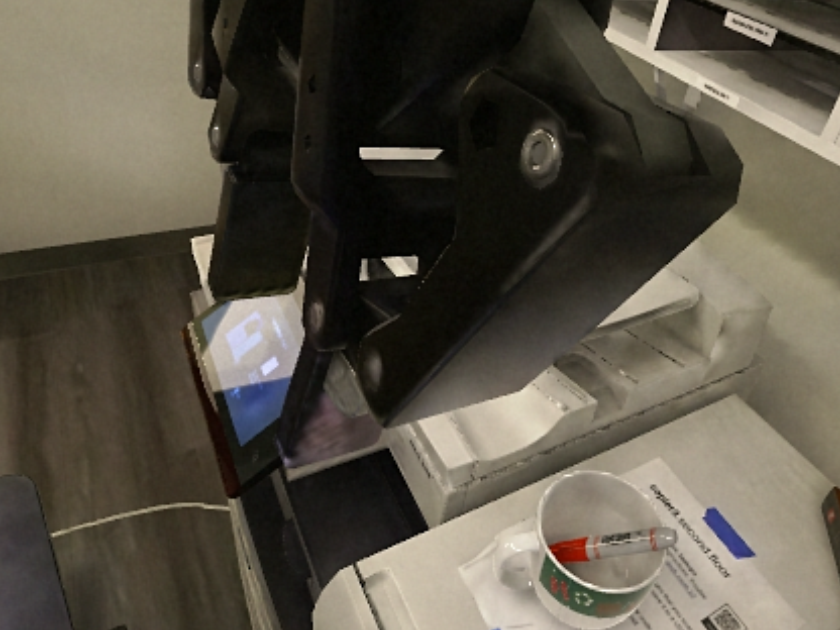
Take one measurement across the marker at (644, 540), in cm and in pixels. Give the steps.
Physical size ≈ 8.8 cm
Opposite edges: (585, 549), (678, 536)
Apparent size = √((678 − 585)² + (549 − 536)²) = 94 px
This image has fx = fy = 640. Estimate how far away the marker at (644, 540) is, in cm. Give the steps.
Distance = focal length × physical size ÷ apparent size = 640 × 8.8 ÷ 94 = 59.9 cm
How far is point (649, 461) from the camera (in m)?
0.753
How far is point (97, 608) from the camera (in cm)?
142.5
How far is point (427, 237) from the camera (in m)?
0.120
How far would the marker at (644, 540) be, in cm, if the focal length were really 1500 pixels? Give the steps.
Distance = focal length × physical size ÷ apparent size = 1500 × 8.8 ÷ 94 = 140.4 cm
